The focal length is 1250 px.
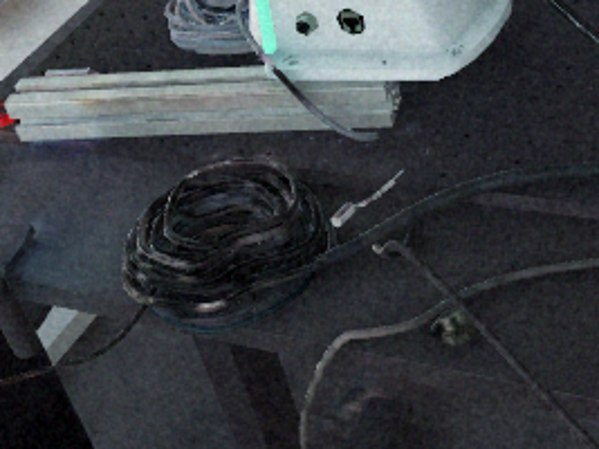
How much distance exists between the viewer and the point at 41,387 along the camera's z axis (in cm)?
136.6

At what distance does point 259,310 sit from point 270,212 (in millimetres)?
104

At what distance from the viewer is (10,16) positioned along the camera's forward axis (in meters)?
1.526

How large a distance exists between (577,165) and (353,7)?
0.216 m

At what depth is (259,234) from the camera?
0.904 m

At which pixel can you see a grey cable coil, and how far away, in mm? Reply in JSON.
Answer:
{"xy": [191, 10], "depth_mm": 1183}

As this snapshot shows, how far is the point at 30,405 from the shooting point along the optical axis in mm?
1354

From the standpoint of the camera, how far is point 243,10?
113.8 cm

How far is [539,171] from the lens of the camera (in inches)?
35.58

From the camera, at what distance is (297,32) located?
1016mm

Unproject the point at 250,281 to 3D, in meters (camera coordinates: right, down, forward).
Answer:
(-0.034, 0.040, 0.883)

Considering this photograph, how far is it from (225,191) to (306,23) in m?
0.145

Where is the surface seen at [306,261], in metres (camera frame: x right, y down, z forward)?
(0.005, 0.027, 0.902)

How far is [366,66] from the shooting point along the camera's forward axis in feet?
3.242

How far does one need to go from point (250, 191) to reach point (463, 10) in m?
0.219

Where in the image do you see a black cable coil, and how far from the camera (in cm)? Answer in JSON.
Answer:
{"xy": [250, 196], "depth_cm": 98.9}
